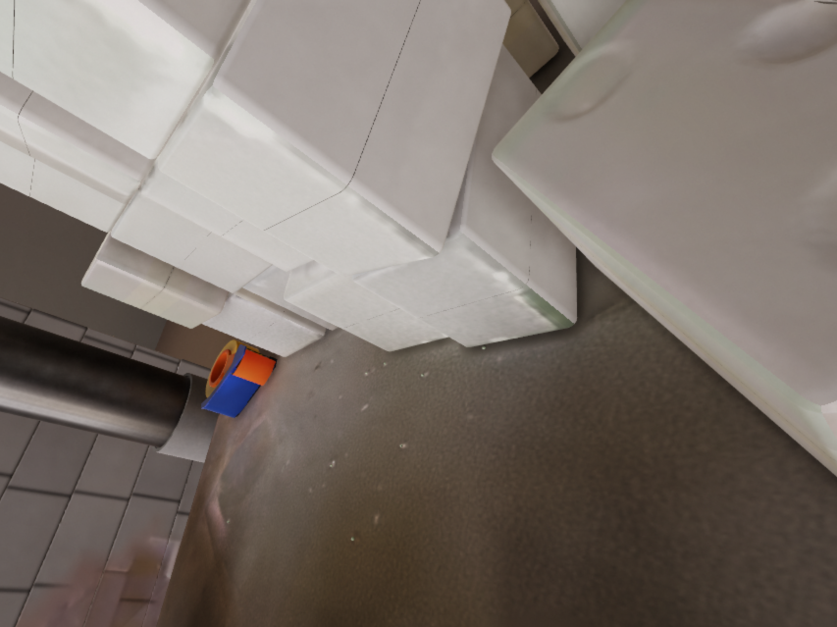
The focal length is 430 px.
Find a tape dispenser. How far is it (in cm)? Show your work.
Position in the image: (239, 373)
Edge pixels: (220, 413), (253, 347)
Size in pixels = sqrt((253 - 220)^2 + (413 - 347)^2) = 74 px
Real size: about 13.1 cm
Depth = focal length * real size / size in pixels = 430 * 13.1 / 74 = 76.1 cm
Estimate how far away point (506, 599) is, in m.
0.31
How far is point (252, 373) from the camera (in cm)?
73.1
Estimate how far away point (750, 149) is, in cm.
16.0
